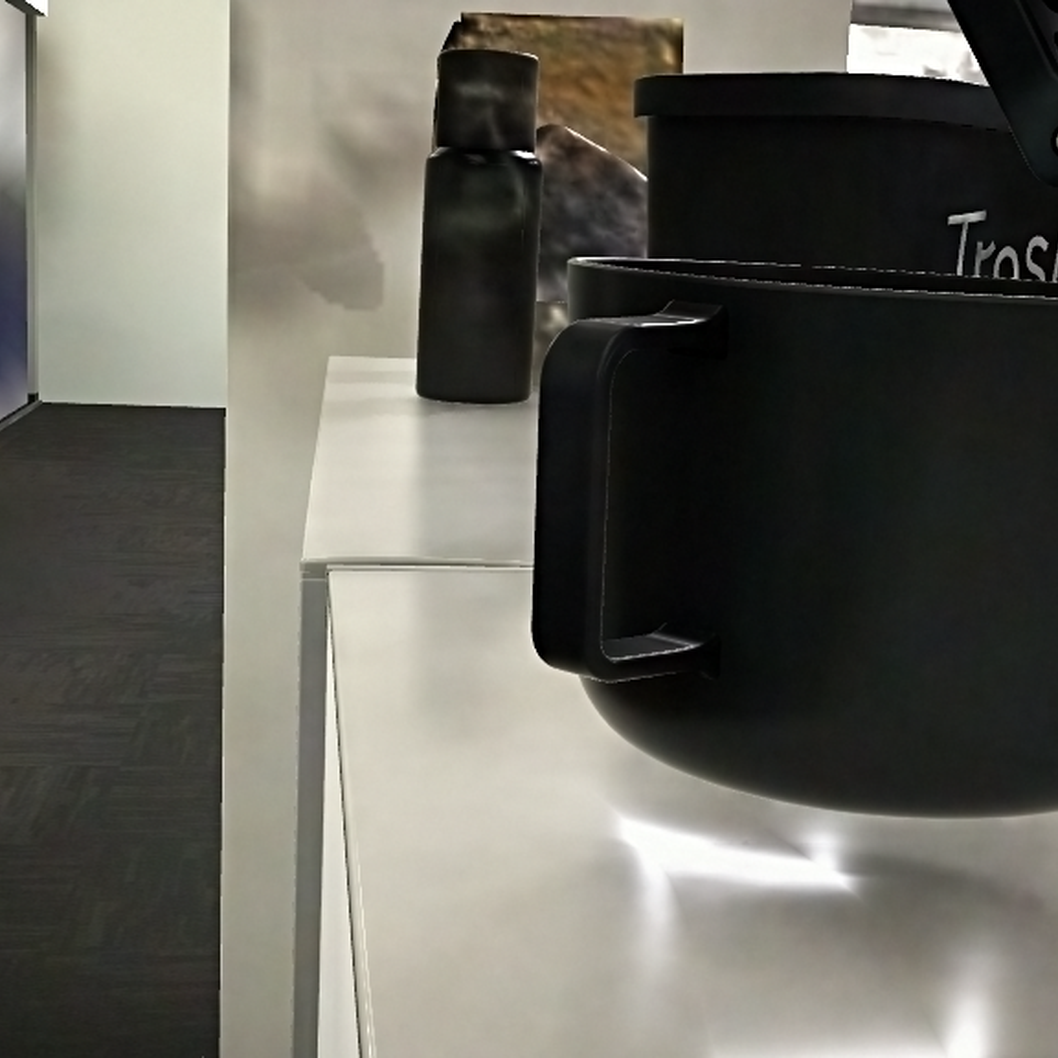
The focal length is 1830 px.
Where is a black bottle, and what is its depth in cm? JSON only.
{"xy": [478, 142], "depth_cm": 115.8}
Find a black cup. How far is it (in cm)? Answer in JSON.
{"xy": [720, 522], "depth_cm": 28.7}
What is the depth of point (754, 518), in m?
0.28
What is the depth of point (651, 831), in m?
0.36
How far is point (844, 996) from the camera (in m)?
0.29
